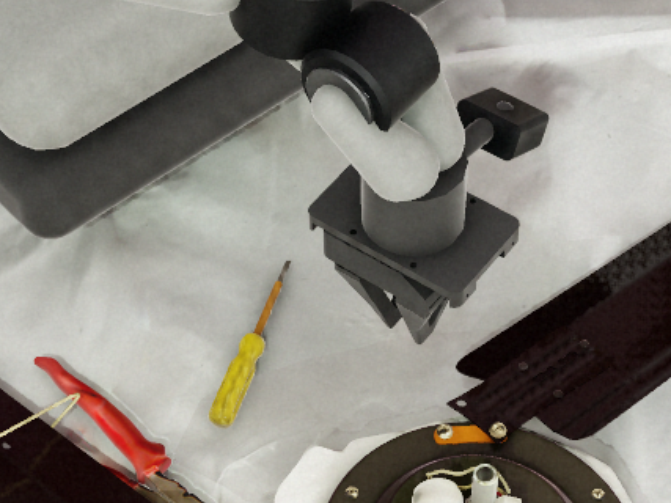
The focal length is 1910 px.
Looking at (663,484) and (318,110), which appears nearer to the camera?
(318,110)

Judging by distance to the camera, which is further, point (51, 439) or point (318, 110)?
point (51, 439)

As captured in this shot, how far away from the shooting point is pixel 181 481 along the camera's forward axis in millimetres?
1260

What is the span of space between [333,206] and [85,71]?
25.7 cm

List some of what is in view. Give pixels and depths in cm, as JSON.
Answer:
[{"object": "yellow-handled screwdriver", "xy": [238, 374], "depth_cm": 129.6}, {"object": "red-handled pliers", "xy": [154, 455], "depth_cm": 125.3}]

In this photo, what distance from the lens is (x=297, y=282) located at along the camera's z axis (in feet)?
4.496

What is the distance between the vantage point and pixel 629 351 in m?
1.255

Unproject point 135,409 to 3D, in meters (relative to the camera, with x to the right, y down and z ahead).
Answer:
(-0.135, 0.107, 1.298)

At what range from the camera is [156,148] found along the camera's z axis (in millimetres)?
1324

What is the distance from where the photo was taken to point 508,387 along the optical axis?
1228 mm

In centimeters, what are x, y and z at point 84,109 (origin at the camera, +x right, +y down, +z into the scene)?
(-16.6, -9.4, 125.5)

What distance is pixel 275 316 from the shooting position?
134.9 centimetres

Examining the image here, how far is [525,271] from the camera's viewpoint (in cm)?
137.6

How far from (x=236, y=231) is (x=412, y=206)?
40.1 centimetres

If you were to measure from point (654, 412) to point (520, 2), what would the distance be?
408mm

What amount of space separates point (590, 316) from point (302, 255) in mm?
220

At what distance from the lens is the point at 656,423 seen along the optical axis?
1289 millimetres
